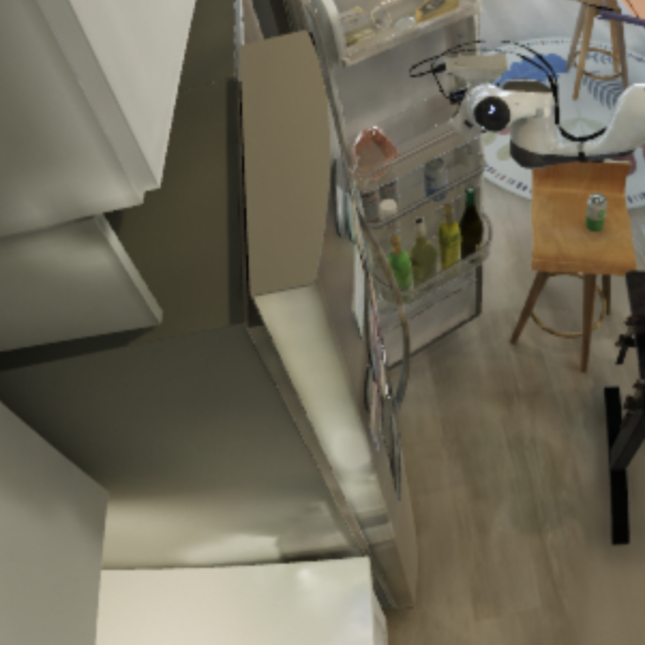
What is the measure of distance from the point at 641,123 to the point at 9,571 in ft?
3.866

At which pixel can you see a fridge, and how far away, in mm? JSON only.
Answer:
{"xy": [283, 127], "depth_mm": 644}

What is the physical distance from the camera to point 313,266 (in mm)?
530

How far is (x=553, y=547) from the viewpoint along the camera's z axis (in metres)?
1.984

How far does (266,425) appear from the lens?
2.435ft

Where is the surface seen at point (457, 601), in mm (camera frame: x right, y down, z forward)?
(459, 919, 1948)

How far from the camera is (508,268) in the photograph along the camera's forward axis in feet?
8.767

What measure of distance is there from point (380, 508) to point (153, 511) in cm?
37.0

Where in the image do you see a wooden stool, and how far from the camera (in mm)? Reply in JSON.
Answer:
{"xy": [568, 243], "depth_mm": 1952}

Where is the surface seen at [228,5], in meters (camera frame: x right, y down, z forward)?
(-0.146, -0.515, 0.939)

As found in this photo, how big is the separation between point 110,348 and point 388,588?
128.7 centimetres

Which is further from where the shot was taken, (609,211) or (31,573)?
(609,211)

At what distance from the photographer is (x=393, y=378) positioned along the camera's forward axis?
8.133 feet

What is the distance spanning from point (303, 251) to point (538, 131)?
0.817 metres

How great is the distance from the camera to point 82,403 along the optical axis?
66.2cm

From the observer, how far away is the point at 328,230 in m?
0.573

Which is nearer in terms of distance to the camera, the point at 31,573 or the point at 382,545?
the point at 31,573

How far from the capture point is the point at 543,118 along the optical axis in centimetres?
114.5

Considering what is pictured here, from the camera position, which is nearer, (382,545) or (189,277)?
(189,277)
